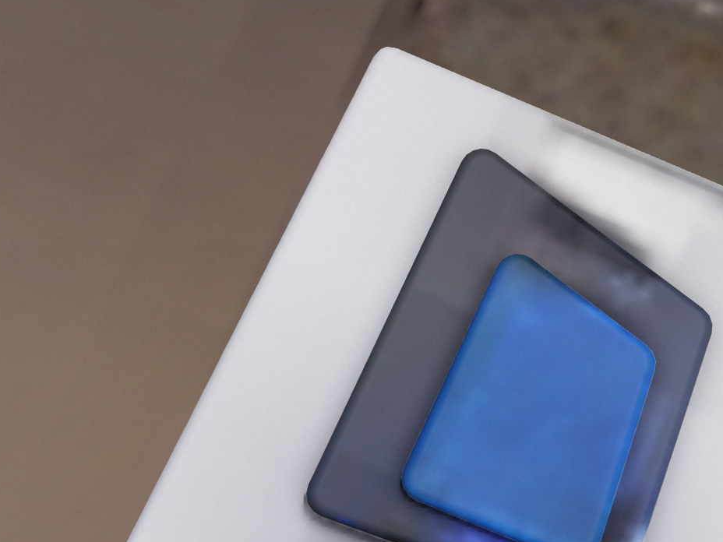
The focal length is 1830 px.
[request] is the camera less than 40 centimeters away from pixel column 151, row 307
A) No
B) Yes
[reply] A
[request] Need the closer of pixel column 78, row 302 and pixel column 458, row 392 to the camera.
A) pixel column 458, row 392
B) pixel column 78, row 302
[reply] A
[request] What's the distance to pixel column 277, row 238 from the camera position?
A) 44.4 centimeters
B) 143.7 centimeters
C) 65.7 centimeters
D) 97.2 centimeters
[reply] D
[request] closer to camera: pixel column 71, row 258 or pixel column 273, row 440?
A) pixel column 71, row 258
B) pixel column 273, row 440
[reply] B
[request] From the camera's point of view, is pixel column 65, row 6 more than 210 centimeters away?
A) No
B) Yes
[reply] A
[request] Give me the direct distance from pixel column 71, row 258 to pixel column 458, row 392.
A) 19.8 centimeters
B) 40.9 centimeters
[reply] B
